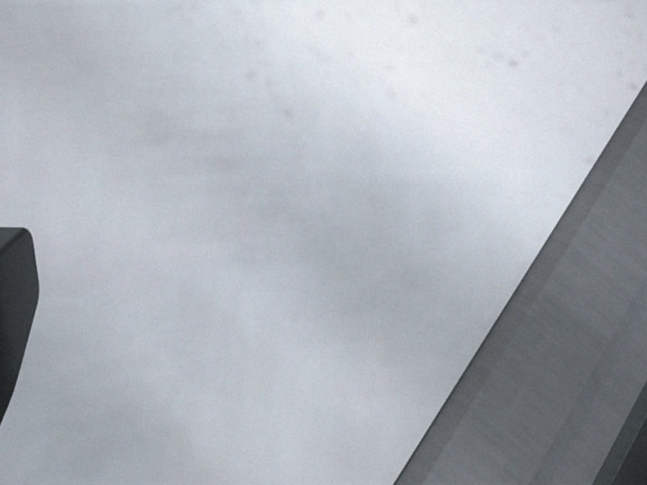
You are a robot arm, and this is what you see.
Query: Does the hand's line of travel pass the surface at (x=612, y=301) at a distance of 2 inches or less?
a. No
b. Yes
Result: a
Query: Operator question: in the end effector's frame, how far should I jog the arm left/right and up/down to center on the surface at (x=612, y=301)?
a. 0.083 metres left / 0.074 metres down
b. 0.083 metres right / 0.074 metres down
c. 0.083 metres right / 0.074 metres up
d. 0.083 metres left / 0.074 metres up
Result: b
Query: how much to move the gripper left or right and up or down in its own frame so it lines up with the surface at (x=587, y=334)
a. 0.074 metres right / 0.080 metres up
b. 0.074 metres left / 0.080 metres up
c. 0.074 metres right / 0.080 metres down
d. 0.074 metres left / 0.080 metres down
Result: c
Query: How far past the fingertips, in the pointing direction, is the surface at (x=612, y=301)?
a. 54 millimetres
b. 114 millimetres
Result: b
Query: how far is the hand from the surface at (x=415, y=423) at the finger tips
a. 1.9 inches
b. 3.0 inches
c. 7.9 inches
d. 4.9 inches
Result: d
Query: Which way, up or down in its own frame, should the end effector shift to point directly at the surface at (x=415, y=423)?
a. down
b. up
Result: a
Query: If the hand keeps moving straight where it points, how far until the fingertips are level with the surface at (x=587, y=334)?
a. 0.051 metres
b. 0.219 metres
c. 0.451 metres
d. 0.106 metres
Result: d
